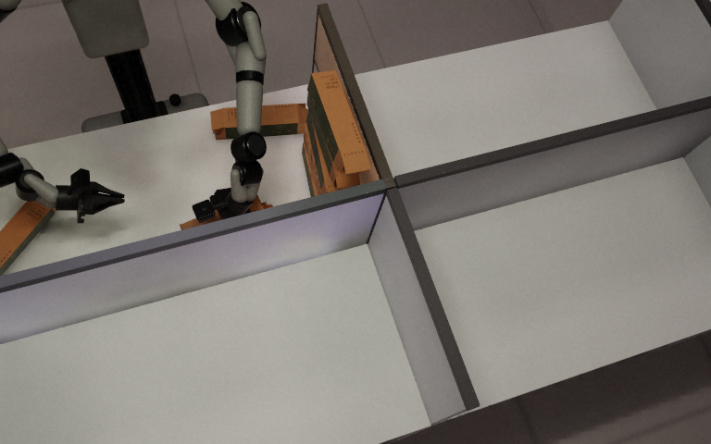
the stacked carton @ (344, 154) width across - 0.3 feet
